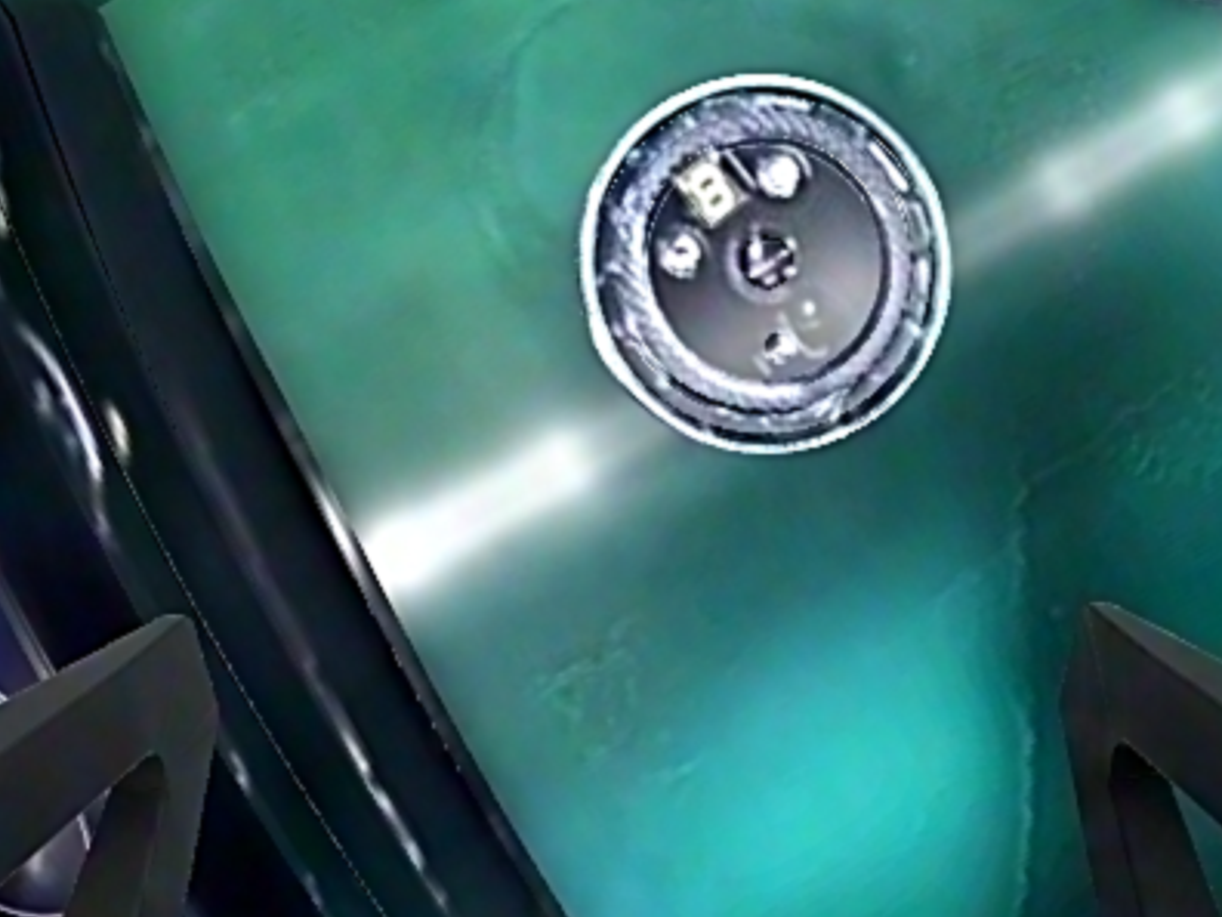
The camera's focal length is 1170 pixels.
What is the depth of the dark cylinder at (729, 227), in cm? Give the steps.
Real span ~ 7.1 cm
Opposite edges: (631, 129), (897, 396)
Span in pixels = sqrt((897 - 631)**2 + (396 - 129)**2) = 377 px
Depth = focal length * real span / span in pixels = 1170 * 7.1 / 377 = 22.0 cm
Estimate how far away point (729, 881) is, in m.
0.29
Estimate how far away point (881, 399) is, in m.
0.22
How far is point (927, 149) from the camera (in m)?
0.29
